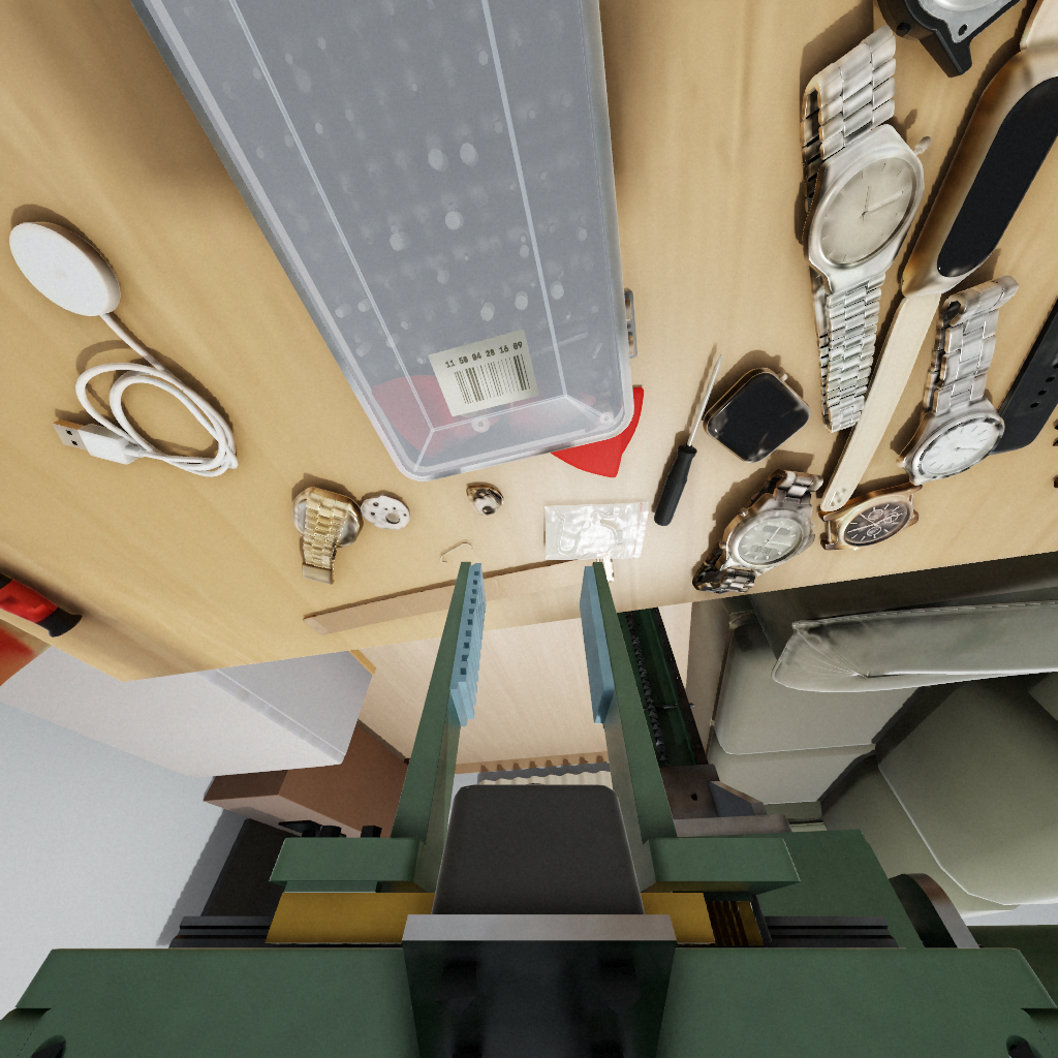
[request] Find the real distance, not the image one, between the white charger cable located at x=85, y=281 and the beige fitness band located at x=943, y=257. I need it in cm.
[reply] 31.0
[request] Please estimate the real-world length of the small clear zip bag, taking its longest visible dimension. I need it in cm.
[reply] 5.9
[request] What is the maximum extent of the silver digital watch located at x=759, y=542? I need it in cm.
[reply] 8.8
